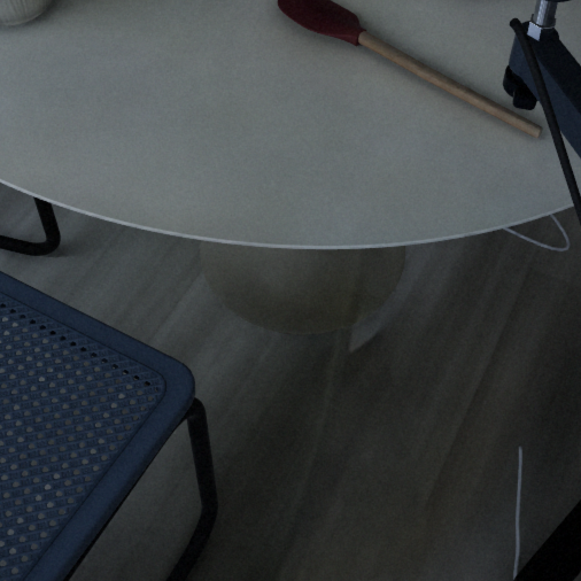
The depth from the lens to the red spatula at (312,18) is 0.93 meters.
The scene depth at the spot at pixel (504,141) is 0.85 meters.
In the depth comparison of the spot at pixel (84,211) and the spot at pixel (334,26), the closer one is the spot at pixel (84,211).
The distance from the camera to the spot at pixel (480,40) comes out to 0.93 meters.
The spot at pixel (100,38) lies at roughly 0.93 meters from the camera.
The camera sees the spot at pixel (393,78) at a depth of 0.90 meters.
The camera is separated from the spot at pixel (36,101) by 0.88 meters.
